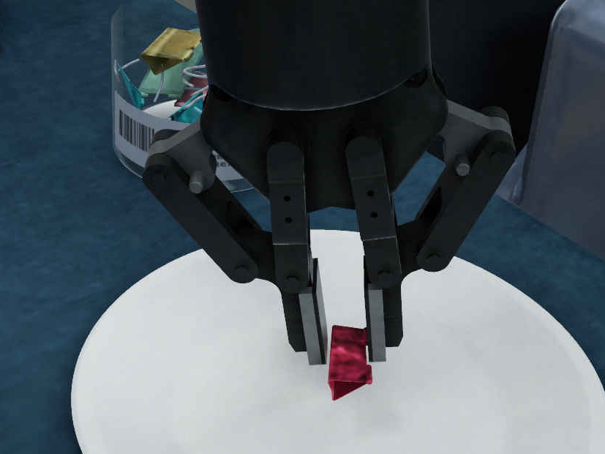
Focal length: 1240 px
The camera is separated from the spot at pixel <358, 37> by 37.2 cm.
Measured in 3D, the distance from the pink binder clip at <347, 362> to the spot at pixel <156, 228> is 15.3 cm.
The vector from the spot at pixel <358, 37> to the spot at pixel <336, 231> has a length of 19.9 cm.
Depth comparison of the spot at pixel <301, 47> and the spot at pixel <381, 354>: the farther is the spot at pixel <381, 354>.
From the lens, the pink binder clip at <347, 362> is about 46.6 cm away.
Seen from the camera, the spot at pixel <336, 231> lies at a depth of 56.1 cm.
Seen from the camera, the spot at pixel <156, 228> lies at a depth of 58.3 cm.
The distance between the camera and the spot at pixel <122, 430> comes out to 45.8 cm.
